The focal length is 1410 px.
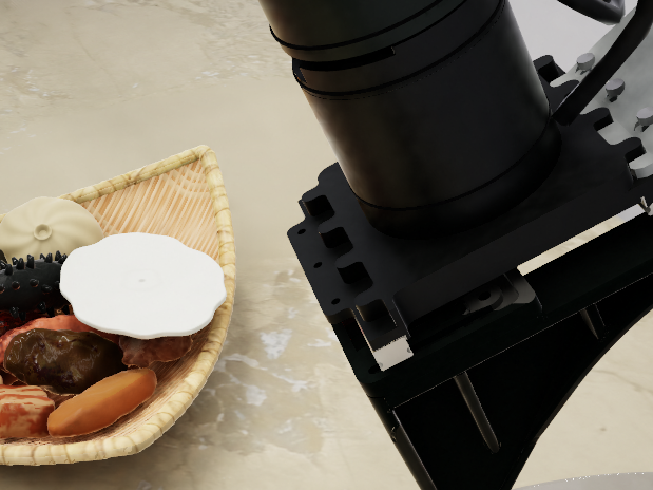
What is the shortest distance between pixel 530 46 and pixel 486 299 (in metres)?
0.517

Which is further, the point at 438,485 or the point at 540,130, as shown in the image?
the point at 438,485

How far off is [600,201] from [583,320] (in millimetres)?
42

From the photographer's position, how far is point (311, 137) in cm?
90.6

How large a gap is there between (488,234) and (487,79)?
1.55 inches

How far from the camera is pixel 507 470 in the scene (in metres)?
0.405

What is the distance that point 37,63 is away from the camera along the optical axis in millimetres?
1004

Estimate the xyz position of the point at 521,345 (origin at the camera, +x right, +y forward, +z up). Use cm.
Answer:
(5.3, 38.4, -2.7)

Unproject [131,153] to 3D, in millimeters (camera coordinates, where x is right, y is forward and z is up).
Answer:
(-122, 883, 57)

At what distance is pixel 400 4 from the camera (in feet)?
1.071

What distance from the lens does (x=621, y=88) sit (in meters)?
0.382

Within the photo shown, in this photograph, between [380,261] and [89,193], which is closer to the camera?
[380,261]

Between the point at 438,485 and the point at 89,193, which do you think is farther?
the point at 89,193

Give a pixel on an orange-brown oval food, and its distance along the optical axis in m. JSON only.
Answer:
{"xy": [107, 393], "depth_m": 0.603}

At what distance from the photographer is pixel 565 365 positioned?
38.6cm

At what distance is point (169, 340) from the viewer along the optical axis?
63.6 centimetres

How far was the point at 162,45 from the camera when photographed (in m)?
1.036

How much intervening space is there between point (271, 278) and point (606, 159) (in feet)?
1.349
